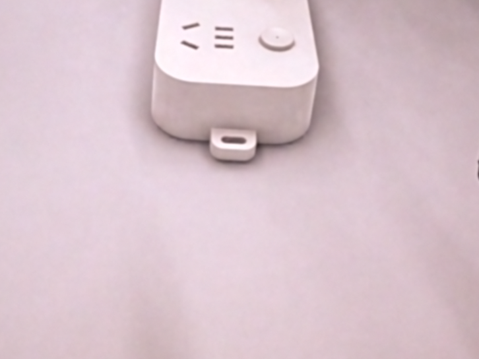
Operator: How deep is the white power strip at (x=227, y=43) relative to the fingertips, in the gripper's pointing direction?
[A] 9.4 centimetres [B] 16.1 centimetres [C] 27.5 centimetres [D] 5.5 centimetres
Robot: [B]
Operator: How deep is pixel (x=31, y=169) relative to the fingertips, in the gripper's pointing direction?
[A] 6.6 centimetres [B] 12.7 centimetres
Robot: [B]
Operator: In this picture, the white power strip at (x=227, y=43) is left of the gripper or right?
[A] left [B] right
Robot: [B]
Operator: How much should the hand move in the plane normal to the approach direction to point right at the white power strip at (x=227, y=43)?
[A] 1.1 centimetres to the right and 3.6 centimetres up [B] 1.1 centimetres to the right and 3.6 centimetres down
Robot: [B]
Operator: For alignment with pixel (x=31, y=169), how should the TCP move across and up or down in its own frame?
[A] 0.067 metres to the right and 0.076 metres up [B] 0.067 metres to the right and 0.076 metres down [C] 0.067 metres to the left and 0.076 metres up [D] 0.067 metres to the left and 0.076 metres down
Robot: [D]
